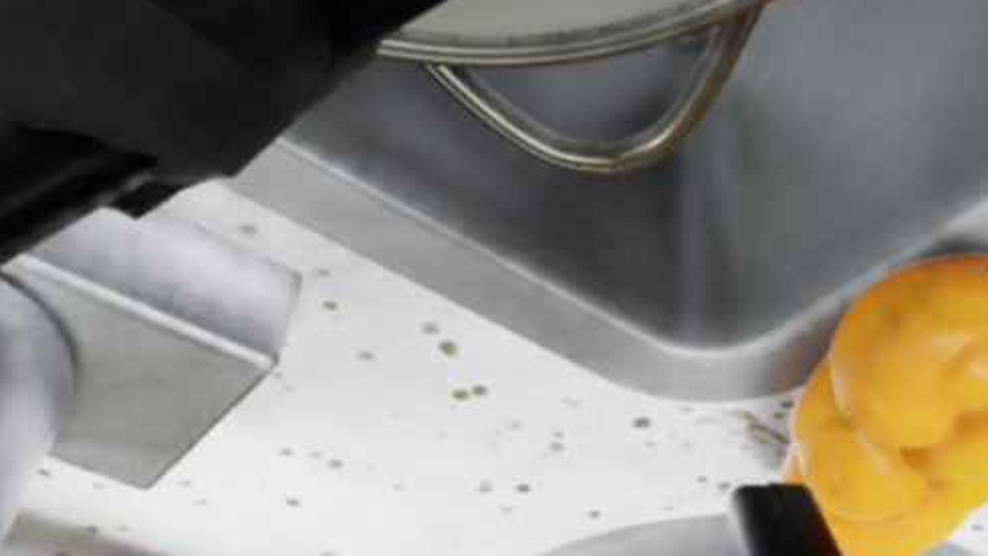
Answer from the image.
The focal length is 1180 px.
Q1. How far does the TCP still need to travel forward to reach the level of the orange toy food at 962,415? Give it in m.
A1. 0.010m

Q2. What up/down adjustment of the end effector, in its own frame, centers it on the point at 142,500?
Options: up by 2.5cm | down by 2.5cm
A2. down by 2.5cm

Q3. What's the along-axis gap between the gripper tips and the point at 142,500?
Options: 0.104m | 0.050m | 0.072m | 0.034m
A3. 0.072m

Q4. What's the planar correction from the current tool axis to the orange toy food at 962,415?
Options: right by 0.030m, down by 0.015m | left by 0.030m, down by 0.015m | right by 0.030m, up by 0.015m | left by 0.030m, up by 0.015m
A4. right by 0.030m, up by 0.015m

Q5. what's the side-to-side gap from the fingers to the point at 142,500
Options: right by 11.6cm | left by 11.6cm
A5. left by 11.6cm

